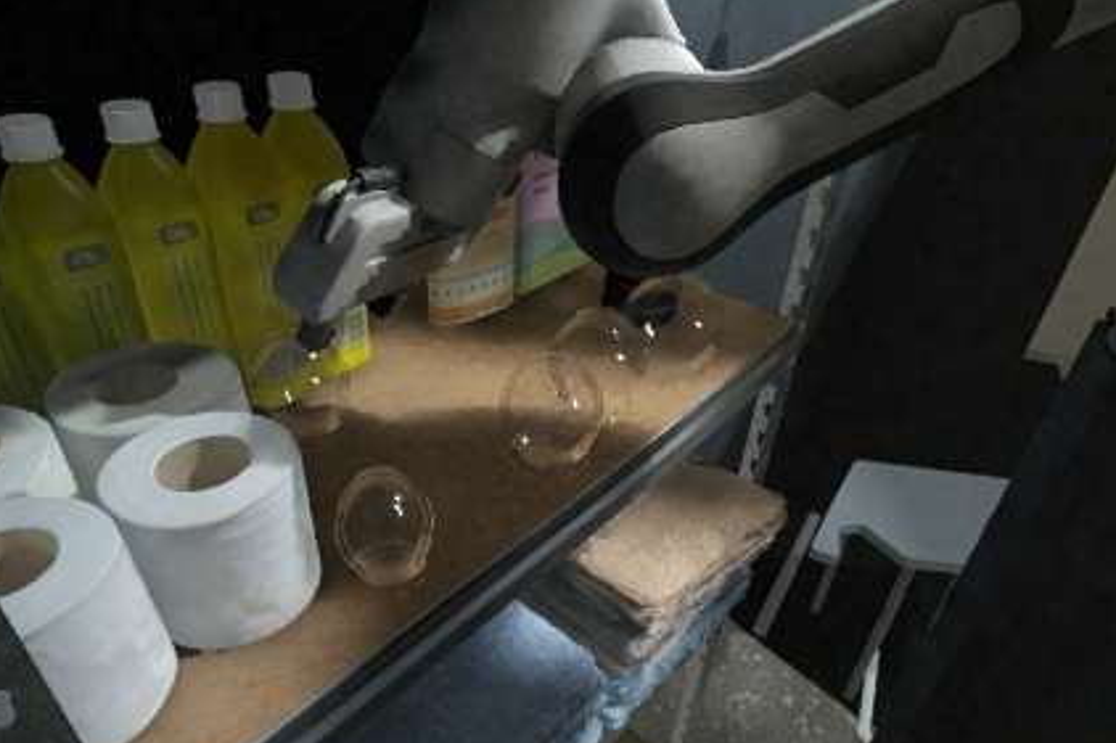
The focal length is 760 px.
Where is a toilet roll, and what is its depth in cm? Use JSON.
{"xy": [231, 575], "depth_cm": 40.6}
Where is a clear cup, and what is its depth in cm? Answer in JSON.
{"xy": [532, 397], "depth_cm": 52.7}
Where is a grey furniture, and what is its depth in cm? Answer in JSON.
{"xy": [918, 524], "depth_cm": 141.2}
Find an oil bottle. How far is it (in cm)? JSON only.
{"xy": [70, 276], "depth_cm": 46.9}
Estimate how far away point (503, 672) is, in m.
0.648
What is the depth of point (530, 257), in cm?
79.8
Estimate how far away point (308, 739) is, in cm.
41.6
